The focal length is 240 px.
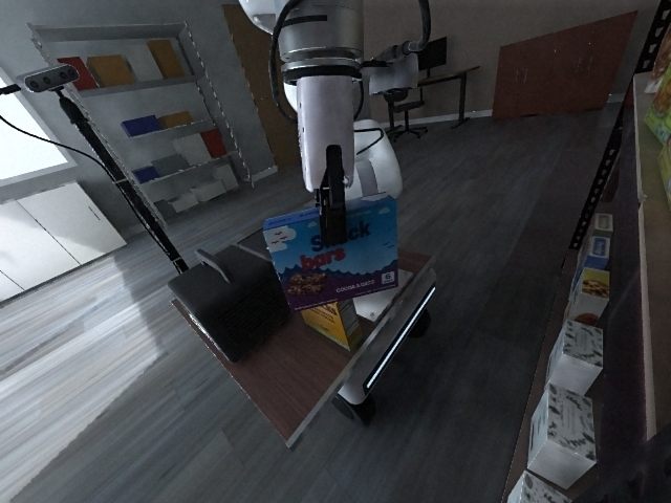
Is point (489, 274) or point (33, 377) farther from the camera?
point (33, 377)

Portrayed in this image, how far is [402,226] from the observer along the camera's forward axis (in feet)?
5.610

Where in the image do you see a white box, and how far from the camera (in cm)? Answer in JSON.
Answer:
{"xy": [569, 436], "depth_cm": 45.2}

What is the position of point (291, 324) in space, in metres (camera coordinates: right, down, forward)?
(-0.115, 0.192, 0.637)

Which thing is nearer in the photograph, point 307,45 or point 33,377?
point 307,45

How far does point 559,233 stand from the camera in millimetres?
1303

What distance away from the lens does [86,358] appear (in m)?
1.295

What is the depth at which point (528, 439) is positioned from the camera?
59.0cm

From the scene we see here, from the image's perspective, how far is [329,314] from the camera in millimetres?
495

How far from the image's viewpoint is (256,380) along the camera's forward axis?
1.720 feet

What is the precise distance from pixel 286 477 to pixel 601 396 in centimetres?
88.2

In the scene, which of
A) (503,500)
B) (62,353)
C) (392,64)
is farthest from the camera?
(62,353)

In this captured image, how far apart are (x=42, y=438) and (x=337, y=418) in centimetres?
121.0

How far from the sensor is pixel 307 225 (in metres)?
0.288

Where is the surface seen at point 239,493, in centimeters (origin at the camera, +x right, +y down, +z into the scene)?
(-27.6, 69.6, 69.4)

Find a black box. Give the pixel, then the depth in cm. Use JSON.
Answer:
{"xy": [235, 306], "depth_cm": 52.6}

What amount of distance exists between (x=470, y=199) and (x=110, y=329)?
2558 mm

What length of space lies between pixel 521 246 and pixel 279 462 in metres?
1.444

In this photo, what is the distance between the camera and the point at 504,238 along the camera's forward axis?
4.479 ft
